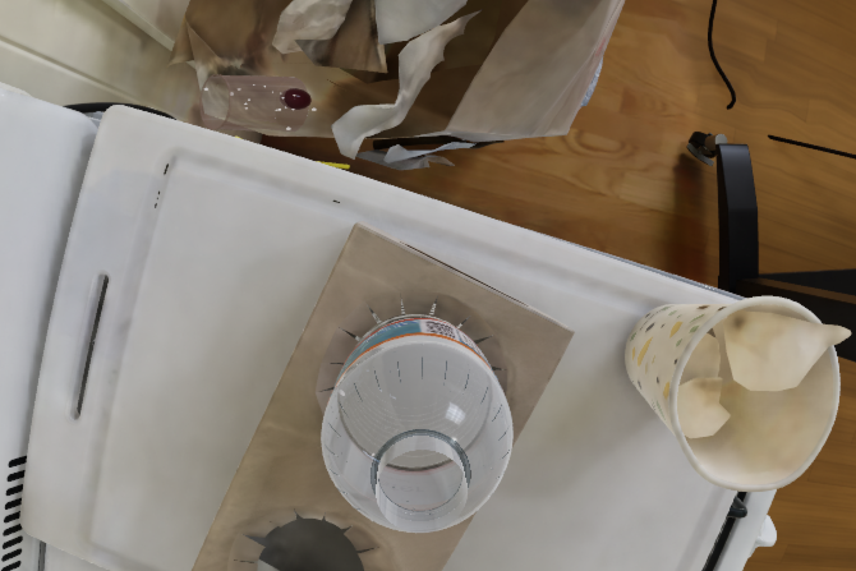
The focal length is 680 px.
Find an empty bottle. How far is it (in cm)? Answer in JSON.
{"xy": [412, 474], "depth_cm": 26.8}
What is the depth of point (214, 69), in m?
0.560
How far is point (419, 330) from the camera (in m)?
0.238
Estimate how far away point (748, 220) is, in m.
1.175
